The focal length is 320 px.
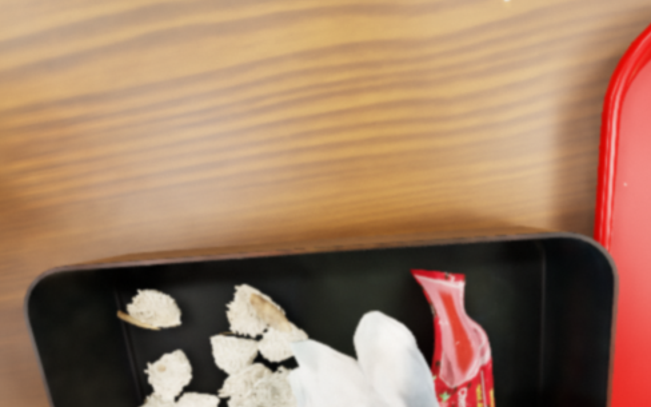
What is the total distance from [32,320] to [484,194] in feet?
0.760

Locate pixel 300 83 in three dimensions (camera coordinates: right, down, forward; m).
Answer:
(-0.010, -0.062, 0.173)

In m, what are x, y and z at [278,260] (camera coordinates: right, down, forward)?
(-0.024, 0.034, 0.186)

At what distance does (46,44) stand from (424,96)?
0.203 m

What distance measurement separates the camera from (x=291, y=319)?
190 millimetres

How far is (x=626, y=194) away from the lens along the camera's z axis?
149 mm

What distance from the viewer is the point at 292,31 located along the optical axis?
0.557 ft

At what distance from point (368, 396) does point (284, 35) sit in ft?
0.569

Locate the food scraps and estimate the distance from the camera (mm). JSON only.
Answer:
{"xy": [238, 384], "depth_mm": 182}

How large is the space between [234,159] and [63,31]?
0.109m

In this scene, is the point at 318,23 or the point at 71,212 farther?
the point at 71,212

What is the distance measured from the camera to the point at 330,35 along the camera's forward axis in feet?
0.548

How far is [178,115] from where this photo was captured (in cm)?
18.6

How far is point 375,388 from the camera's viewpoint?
0.120 m

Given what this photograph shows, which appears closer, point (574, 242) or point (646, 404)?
point (574, 242)

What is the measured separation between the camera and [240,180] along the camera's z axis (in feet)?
0.610

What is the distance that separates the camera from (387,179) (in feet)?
0.566

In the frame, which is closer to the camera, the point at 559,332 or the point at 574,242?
the point at 574,242
